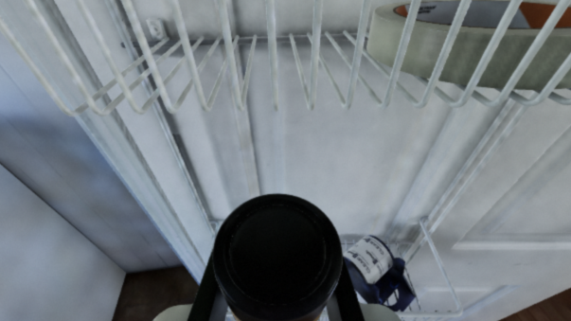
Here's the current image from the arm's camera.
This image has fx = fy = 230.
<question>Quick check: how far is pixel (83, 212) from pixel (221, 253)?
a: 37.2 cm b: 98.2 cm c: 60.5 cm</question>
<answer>b</answer>
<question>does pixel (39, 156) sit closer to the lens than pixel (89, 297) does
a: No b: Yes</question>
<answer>b</answer>
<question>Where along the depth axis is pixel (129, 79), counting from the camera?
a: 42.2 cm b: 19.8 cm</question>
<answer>b</answer>
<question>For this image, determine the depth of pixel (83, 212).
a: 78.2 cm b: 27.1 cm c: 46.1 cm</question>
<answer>a</answer>
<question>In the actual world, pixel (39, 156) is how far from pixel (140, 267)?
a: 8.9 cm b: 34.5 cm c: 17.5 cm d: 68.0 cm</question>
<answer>d</answer>
